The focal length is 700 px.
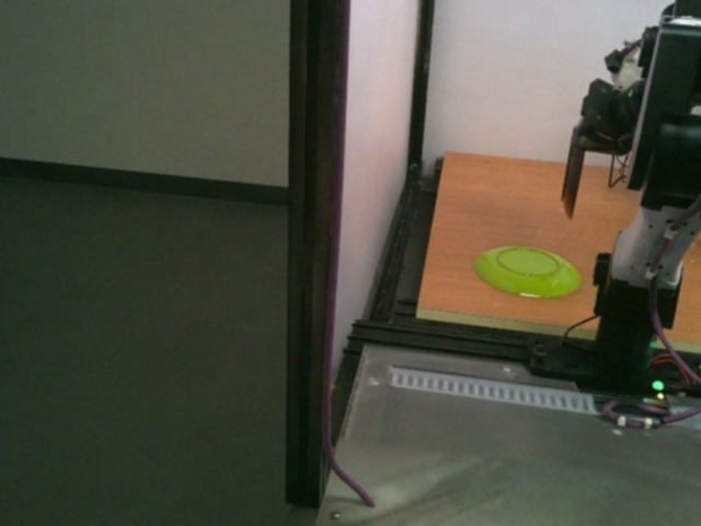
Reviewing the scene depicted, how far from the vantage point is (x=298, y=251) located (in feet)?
1.61

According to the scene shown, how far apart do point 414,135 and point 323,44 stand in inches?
43.20

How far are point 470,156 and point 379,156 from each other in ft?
1.81

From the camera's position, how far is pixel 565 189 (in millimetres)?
968

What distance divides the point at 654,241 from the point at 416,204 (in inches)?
31.06

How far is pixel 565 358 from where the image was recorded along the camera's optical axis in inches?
31.36

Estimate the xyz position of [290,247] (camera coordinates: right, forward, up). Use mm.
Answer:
(-42, 490, 11)

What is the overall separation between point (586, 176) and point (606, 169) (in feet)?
0.26

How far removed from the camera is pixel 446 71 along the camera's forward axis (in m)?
1.45

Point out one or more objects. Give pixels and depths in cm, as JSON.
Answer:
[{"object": "lime green plate", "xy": [560, 278], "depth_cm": 96.9}]

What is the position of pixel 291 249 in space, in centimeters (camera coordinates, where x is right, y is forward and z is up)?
(-4.1, 49.1, 1.0)

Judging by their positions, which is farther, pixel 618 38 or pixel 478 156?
pixel 478 156

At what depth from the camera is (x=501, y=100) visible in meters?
1.46

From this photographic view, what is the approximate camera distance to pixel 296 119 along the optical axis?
17.66 inches

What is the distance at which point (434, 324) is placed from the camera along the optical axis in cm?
89.9

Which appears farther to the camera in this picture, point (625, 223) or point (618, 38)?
point (618, 38)

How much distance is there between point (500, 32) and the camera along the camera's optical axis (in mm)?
1403

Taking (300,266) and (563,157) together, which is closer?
(300,266)
